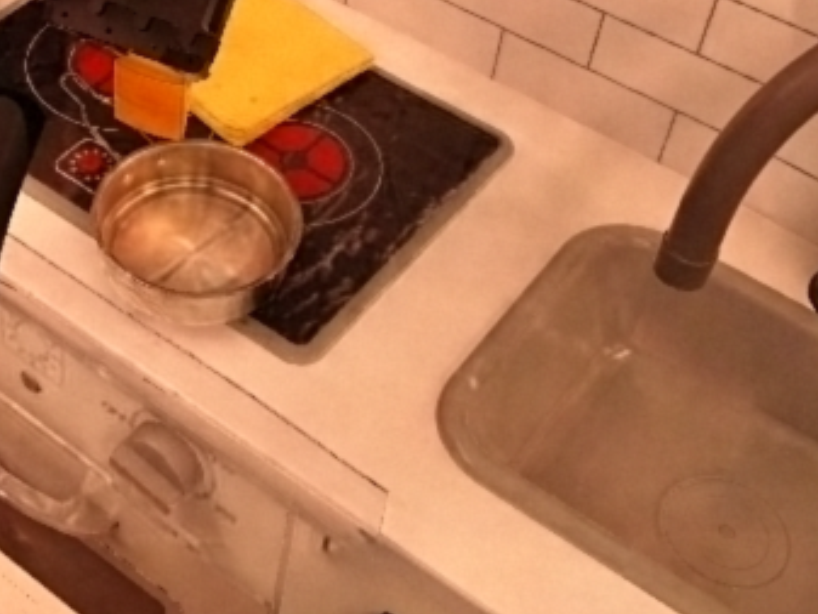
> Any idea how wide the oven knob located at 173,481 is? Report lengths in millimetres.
40 mm
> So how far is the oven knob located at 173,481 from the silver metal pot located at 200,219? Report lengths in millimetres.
125 mm
